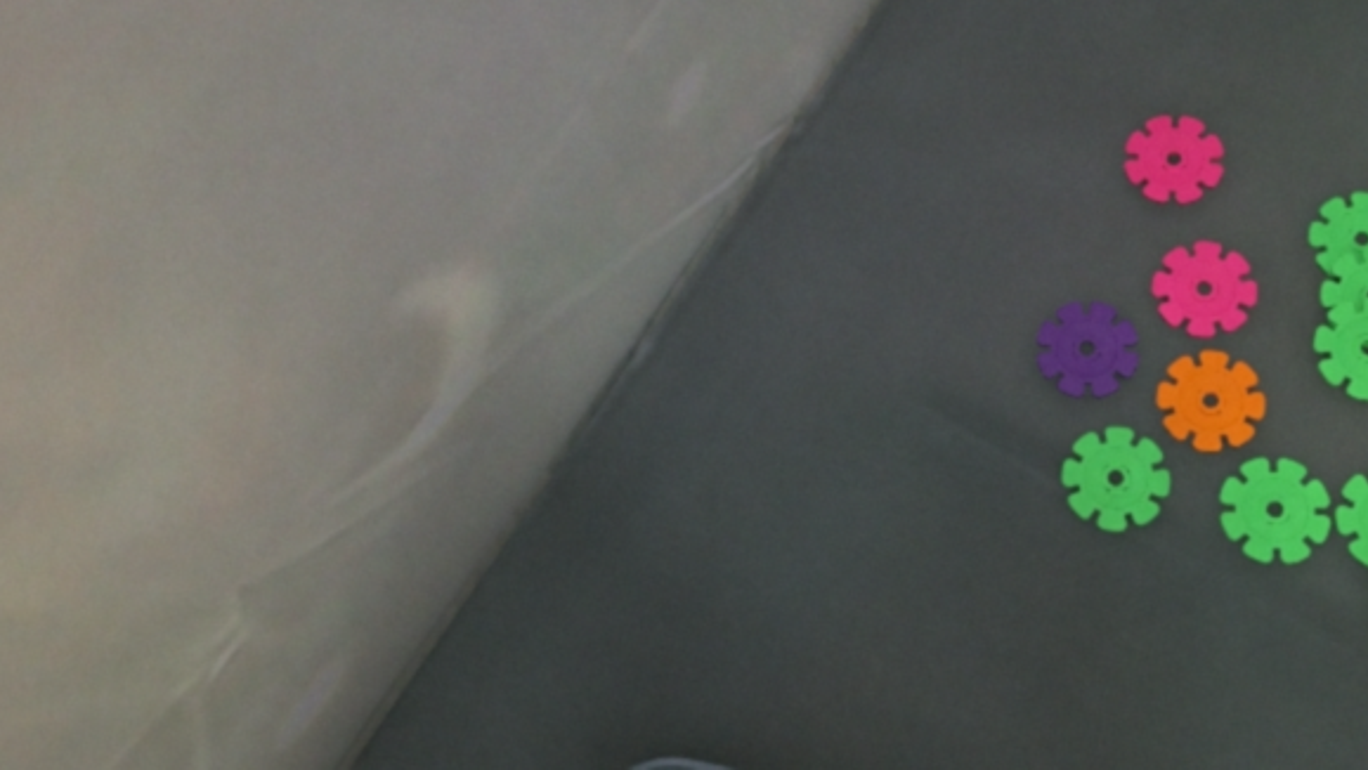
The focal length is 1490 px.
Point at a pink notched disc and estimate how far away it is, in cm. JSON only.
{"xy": [1168, 140], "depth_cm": 49.6}
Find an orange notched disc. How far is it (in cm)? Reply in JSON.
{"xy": [1191, 416], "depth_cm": 46.0}
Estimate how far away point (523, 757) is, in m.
0.45
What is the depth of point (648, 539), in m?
0.47
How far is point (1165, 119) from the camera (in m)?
0.50
